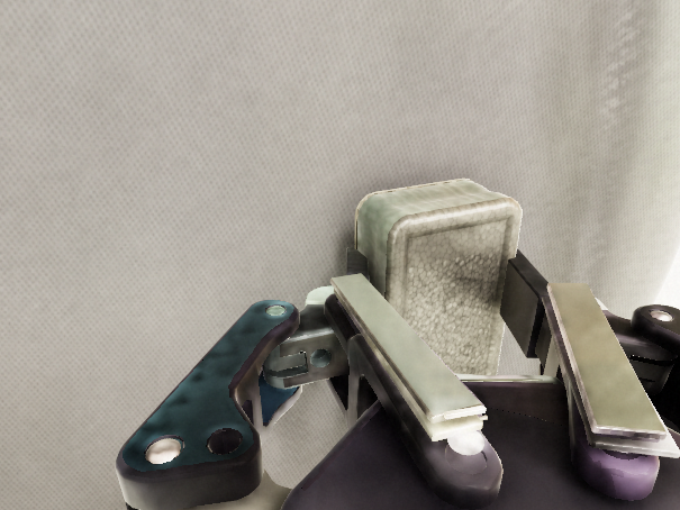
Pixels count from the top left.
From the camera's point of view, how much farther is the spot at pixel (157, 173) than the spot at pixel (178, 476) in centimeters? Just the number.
8.1
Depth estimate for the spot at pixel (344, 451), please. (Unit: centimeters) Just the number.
8.2
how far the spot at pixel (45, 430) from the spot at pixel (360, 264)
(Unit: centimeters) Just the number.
14.2
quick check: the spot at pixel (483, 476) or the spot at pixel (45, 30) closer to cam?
spot at pixel (483, 476)
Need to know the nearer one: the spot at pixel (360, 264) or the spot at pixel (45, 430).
spot at pixel (360, 264)
